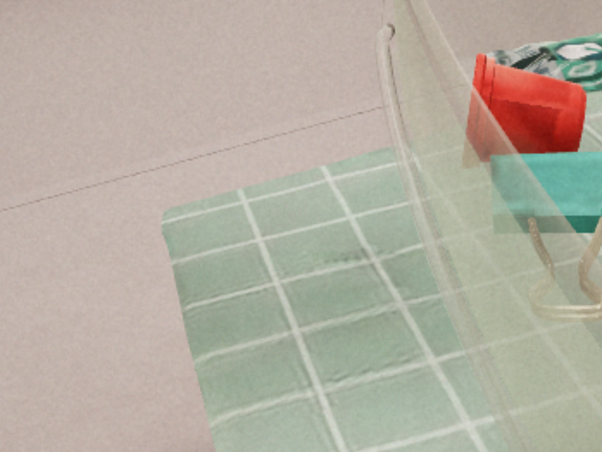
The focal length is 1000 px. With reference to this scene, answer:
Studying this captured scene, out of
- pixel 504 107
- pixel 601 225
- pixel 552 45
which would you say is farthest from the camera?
pixel 552 45

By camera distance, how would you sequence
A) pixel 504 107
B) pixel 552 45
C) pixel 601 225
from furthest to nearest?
pixel 552 45 → pixel 504 107 → pixel 601 225

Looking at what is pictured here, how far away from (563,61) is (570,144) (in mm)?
52

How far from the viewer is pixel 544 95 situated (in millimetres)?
248

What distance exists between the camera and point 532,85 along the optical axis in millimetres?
250

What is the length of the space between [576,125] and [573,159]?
10 millimetres

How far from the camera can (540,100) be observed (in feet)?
0.813

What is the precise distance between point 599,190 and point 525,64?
0.245 feet

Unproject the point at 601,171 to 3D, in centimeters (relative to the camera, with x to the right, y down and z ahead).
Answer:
(7.1, -1.3, 23.9)

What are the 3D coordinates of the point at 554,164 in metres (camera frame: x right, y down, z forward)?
(0.061, -0.015, 0.242)

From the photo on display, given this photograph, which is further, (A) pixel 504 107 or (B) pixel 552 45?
(B) pixel 552 45

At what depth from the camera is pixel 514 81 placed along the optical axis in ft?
0.819

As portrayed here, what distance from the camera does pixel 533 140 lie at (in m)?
0.249

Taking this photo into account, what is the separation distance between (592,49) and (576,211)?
0.082 m

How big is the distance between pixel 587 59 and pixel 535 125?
0.175 feet

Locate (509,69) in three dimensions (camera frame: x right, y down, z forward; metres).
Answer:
(0.053, -0.039, 0.254)

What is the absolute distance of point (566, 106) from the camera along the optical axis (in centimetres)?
24.7

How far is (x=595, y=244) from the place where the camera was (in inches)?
8.76

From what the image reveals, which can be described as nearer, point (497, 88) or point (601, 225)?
point (601, 225)

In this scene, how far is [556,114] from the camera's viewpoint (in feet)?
0.811

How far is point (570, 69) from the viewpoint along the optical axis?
0.287 m
